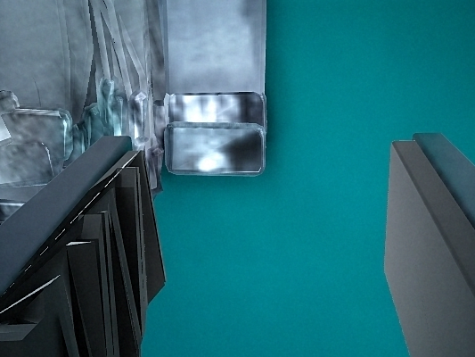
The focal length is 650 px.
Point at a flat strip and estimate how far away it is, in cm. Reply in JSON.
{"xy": [176, 109], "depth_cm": 15.1}
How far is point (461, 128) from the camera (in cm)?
16.0
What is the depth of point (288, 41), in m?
0.152
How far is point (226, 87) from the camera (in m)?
0.150
